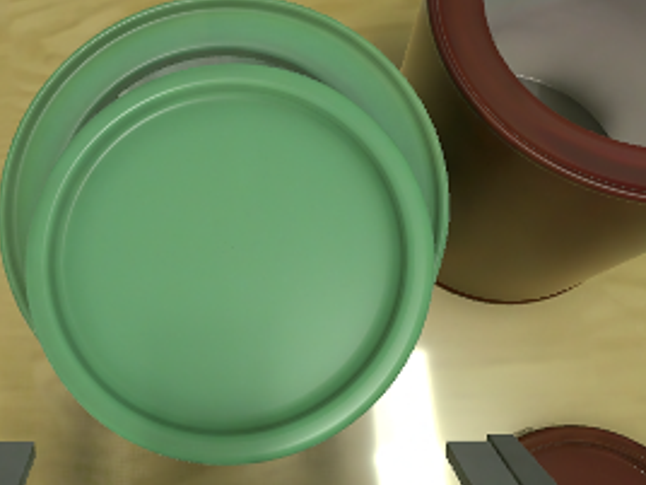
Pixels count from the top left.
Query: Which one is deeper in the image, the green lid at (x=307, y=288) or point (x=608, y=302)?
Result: Point (x=608, y=302)
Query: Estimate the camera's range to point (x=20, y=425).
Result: About 27.3 centimeters
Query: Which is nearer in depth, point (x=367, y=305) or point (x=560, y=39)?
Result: Point (x=367, y=305)
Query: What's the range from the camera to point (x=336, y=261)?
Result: About 14.9 centimeters
